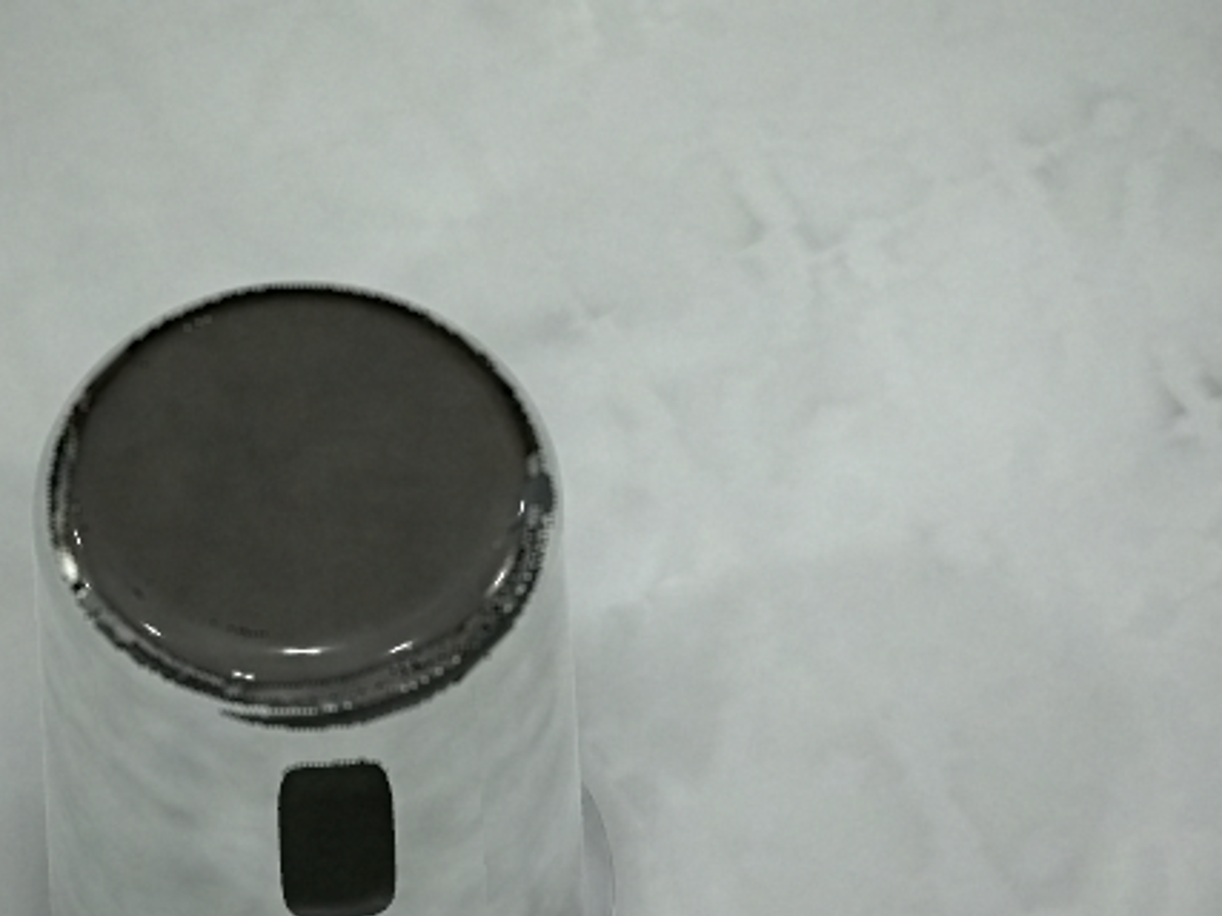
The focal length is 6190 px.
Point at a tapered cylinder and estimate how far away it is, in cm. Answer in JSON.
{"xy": [250, 493], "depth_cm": 47.4}
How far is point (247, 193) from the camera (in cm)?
57.3
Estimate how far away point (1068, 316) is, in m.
0.566
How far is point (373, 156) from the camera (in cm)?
57.6
